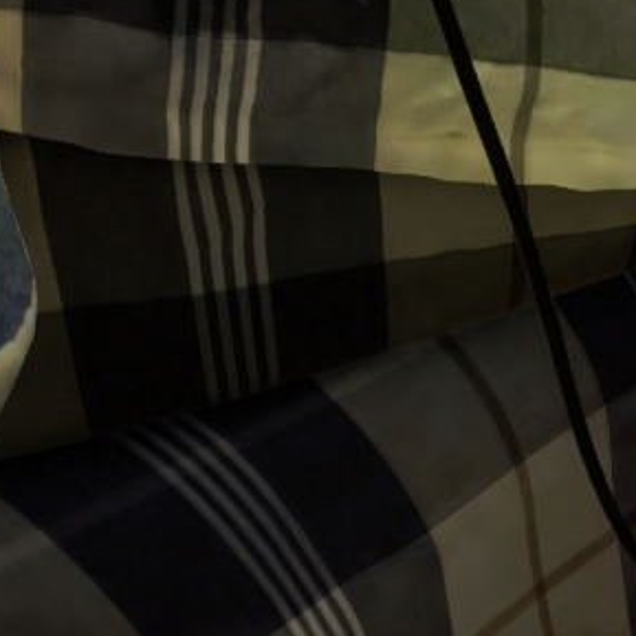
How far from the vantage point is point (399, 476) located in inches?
27.82

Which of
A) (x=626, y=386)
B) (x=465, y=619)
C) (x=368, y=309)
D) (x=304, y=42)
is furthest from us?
(x=626, y=386)

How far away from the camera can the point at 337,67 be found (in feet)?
1.970

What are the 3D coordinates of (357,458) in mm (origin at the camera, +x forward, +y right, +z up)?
(700, 19, -66)

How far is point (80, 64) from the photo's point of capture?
0.540m

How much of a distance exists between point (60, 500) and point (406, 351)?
191 millimetres

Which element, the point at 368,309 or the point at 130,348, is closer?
the point at 130,348

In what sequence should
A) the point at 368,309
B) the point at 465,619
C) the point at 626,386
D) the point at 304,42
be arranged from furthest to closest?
the point at 626,386 → the point at 465,619 → the point at 368,309 → the point at 304,42

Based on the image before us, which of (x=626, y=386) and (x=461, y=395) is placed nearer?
(x=461, y=395)

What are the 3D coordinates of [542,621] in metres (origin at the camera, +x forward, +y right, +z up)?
(0.784, 0.118, -0.160)

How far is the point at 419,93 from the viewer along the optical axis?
2.041ft

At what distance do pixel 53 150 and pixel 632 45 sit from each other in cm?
29.4

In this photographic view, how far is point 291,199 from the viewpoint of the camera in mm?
617

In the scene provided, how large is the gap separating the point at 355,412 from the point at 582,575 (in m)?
0.185

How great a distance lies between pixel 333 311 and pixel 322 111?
110mm

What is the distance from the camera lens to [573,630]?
2.643ft

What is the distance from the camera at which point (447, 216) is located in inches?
26.27

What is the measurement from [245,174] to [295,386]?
0.147 m

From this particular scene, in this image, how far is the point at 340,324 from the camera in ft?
2.233

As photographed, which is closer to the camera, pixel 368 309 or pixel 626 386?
pixel 368 309

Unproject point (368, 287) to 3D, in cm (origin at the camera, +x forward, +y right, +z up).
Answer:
(67.2, 2.3, 1.4)

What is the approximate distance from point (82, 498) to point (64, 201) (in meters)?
0.147

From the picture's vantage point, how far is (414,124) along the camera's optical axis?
2.031ft
